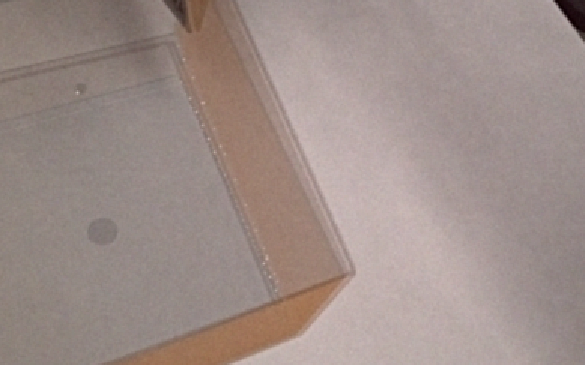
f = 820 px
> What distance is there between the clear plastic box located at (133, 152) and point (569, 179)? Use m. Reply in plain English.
The Euclidean distance from the clear plastic box located at (133, 152) to point (569, 179) measures 0.29 m.
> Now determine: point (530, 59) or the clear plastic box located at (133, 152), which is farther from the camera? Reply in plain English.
Of point (530, 59) and the clear plastic box located at (133, 152), the more distant from the viewpoint is point (530, 59).
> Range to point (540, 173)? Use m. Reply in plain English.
Along the camera's viewing axis, point (540, 173) is 0.50 m out.
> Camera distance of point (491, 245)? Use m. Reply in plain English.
The estimated depth of point (491, 245) from the camera is 0.47 m.
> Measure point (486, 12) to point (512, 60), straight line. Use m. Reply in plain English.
Point (486, 12) and point (512, 60) are 0.04 m apart.
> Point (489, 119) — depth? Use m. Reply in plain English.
The scene depth at point (489, 119) is 0.51 m.
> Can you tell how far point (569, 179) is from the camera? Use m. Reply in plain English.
Along the camera's viewing axis, point (569, 179) is 0.50 m out.
